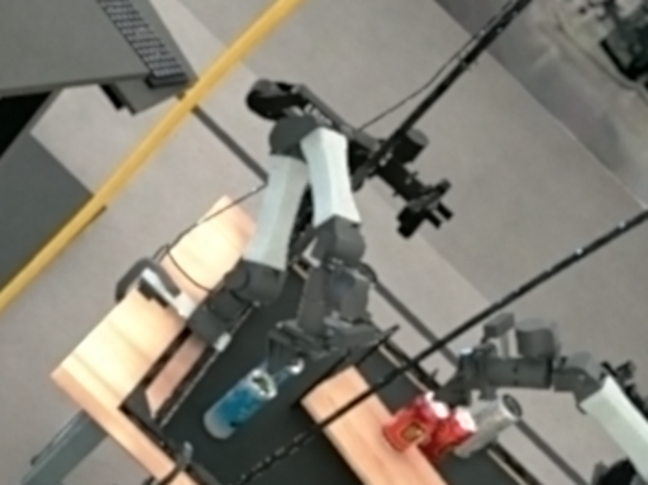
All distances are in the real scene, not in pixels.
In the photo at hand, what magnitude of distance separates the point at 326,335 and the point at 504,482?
2.370 feet

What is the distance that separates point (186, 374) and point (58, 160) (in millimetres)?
1785

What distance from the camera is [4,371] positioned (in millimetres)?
3317

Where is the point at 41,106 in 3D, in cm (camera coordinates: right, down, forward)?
(-55.8, -27.1, 269.7)

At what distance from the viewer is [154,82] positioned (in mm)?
2797

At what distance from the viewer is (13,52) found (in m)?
2.44

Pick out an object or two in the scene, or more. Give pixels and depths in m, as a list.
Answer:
- red cola can (419,421): 2.538 m

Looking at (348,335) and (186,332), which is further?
(186,332)

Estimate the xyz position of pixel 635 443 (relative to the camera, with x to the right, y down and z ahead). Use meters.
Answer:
(0.527, 0.343, 2.398)

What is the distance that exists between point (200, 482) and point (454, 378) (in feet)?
1.69

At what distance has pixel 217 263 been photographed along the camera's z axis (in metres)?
2.68

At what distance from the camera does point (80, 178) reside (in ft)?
13.26

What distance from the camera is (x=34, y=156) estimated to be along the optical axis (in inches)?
154.76

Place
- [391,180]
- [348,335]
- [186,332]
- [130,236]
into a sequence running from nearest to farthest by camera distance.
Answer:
[348,335]
[186,332]
[391,180]
[130,236]

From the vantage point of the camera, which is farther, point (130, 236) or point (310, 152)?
point (130, 236)

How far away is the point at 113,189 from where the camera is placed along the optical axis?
1.24 m

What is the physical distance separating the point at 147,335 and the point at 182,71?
71.4 centimetres

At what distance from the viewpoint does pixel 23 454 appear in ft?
10.44
